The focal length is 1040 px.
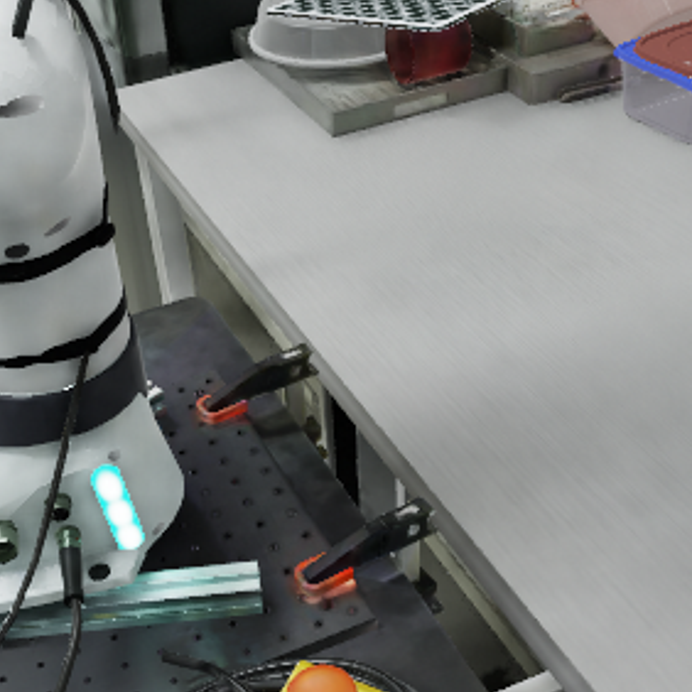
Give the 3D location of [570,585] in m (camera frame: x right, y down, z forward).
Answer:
(0.161, 0.174, 0.769)

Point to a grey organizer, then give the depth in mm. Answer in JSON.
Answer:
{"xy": [548, 74], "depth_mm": 1417}

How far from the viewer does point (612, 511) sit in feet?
2.716

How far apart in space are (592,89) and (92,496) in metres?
1.014

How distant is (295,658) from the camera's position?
64.1 centimetres

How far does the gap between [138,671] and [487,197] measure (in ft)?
2.487

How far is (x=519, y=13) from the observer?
4.847 feet

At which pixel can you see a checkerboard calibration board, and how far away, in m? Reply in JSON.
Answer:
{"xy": [425, 6], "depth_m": 1.438}

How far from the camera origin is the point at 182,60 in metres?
1.644

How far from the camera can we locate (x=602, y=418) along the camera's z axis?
0.918 m

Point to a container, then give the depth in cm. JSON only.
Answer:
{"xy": [649, 99], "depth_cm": 133.9}

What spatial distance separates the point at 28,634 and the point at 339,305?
1.660 ft

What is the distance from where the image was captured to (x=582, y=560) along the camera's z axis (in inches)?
31.01

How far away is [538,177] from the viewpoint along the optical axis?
1273 mm

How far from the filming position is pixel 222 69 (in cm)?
160.9

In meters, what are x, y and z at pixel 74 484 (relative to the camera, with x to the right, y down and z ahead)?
(-0.171, 0.087, 0.640)
